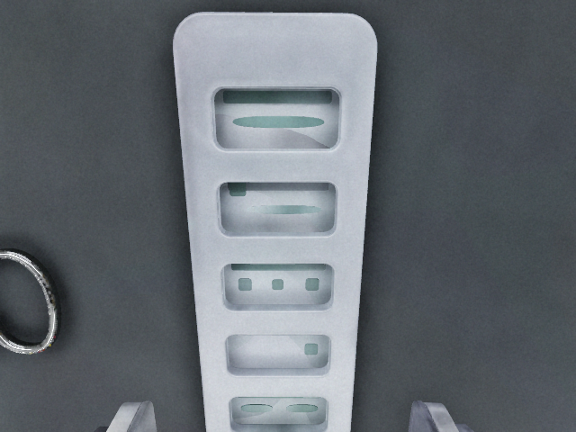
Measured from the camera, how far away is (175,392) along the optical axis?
12.4cm

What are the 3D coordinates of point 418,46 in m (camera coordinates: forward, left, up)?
(0.092, -0.035, 0.046)

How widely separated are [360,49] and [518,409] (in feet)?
0.45

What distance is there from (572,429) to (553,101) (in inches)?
4.75

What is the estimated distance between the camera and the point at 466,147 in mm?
99

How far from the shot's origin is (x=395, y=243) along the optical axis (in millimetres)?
107

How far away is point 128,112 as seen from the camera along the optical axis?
0.10m

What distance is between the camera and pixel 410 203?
10.3 centimetres

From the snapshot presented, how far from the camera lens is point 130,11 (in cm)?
9.0

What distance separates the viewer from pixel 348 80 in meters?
0.09

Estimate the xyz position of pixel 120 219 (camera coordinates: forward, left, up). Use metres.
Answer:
(0.106, 0.052, -0.001)

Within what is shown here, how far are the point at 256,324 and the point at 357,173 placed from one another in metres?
0.06

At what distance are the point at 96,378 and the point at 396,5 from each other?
15.4 cm

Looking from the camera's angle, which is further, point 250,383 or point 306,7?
point 250,383

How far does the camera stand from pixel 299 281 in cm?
10.7

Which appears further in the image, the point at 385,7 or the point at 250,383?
the point at 250,383

